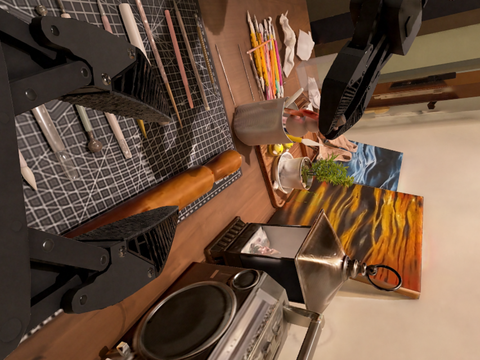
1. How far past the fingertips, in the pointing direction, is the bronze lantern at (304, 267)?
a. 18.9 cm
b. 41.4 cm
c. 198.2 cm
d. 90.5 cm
a.
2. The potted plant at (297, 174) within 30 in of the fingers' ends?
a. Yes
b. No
a.
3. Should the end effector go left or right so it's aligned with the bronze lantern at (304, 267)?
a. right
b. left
a.
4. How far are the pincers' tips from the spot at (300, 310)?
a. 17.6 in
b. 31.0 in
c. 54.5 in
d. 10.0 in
d.
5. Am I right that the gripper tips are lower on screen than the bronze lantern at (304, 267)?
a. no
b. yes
a.
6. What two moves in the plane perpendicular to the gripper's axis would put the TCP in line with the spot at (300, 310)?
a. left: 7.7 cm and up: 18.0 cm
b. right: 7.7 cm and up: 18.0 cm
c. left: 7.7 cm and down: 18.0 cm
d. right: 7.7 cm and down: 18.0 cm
d.
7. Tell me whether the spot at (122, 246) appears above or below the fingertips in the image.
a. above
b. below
b.
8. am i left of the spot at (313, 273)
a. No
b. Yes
b.
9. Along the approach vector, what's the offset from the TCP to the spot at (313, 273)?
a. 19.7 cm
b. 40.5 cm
a.
